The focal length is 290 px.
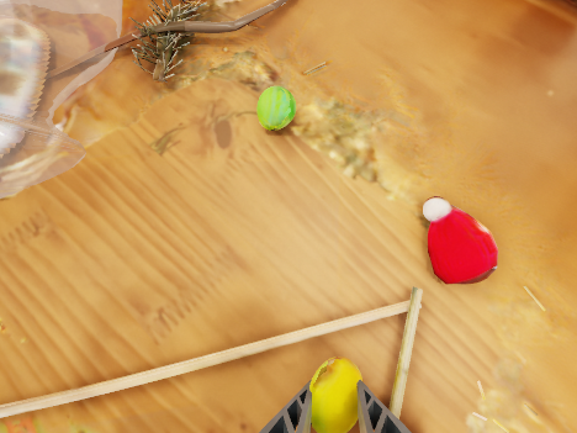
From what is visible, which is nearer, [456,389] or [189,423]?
[456,389]

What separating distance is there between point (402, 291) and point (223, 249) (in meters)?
0.108

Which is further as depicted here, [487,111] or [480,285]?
[487,111]

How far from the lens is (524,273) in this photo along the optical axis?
0.145m

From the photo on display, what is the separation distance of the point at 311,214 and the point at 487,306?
0.114 meters

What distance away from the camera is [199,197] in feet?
0.639

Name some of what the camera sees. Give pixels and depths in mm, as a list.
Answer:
- conifer sprig (163,64): 221 mm
- green ball (278,106): 178 mm
- grey-brown cord (201,27): 216 mm
- red santa hat ornament (456,253): 136 mm

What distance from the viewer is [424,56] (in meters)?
0.196

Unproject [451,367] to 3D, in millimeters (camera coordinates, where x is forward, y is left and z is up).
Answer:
(142, -88, -80)

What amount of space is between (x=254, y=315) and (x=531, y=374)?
151 millimetres

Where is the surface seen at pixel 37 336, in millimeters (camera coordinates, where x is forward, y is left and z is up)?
(188, 131, -64)

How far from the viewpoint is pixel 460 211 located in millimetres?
148

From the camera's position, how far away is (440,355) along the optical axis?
144 millimetres

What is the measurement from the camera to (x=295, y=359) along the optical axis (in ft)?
0.520

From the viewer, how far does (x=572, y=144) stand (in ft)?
0.518

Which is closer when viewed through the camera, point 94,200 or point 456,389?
point 456,389

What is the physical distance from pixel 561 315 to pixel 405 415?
0.335ft

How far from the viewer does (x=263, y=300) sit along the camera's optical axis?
0.558 ft
